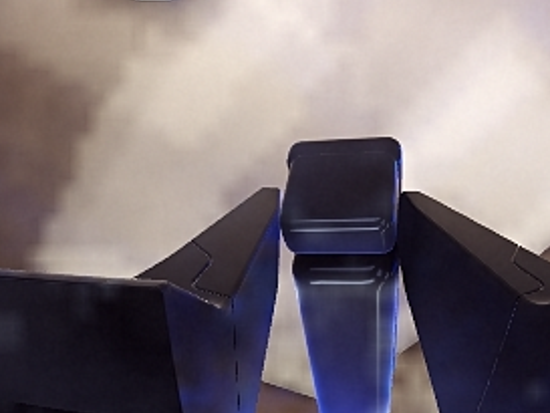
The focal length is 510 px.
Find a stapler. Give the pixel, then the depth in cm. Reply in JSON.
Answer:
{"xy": [361, 305], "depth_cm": 10.5}

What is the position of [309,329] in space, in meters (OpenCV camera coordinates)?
(0.008, 0.028, 0.116)

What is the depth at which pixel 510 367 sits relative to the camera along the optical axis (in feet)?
0.196

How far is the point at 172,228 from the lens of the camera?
284 millimetres

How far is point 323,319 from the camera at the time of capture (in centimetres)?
11.1

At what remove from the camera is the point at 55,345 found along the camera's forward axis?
38mm

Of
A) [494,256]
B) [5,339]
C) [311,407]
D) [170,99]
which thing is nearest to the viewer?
[5,339]

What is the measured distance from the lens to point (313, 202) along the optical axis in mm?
96

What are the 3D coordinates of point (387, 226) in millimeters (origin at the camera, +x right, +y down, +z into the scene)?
(20, 4, 90)

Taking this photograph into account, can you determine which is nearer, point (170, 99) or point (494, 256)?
point (494, 256)

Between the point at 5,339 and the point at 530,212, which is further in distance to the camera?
the point at 530,212

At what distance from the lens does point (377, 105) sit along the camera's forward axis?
8.96 inches

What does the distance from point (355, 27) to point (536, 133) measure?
11.0cm

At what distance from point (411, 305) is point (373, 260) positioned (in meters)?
0.012

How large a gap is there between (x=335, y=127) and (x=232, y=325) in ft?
0.611

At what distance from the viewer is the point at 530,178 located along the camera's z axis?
0.826 feet

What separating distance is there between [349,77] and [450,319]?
6.24 inches

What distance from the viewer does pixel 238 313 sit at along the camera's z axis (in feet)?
0.209
